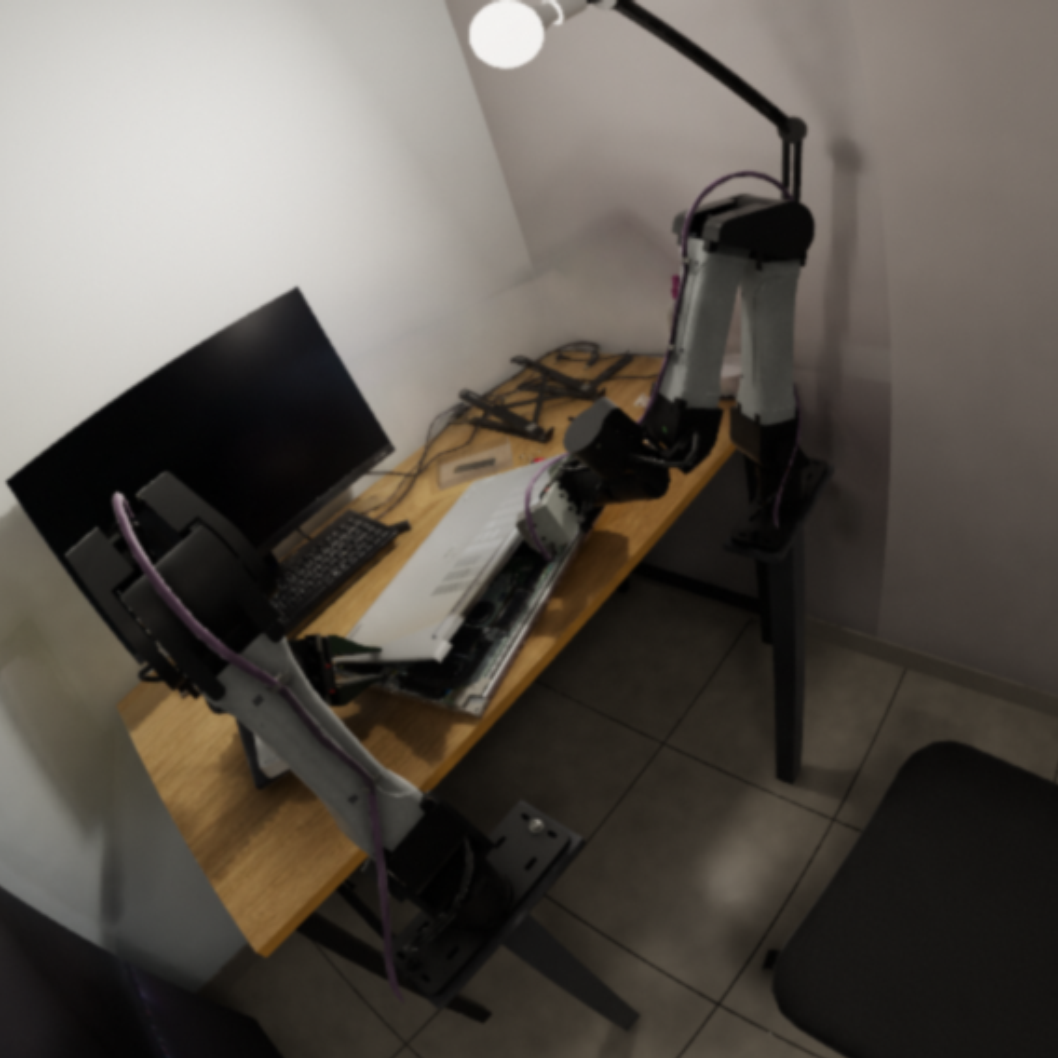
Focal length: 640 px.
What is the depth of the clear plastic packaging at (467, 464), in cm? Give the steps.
Actual size ~ 14.3 cm
Edges: (436, 475), (510, 450)
Apparent size = sqrt((510 - 436)**2 + (475 - 450)**2) = 78 px
Depth = focal length * actual size / apparent size = 640 * 14.3 / 78 = 117.3 cm
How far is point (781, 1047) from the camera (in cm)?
83.9
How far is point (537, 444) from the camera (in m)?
1.15
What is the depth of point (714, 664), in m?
1.58
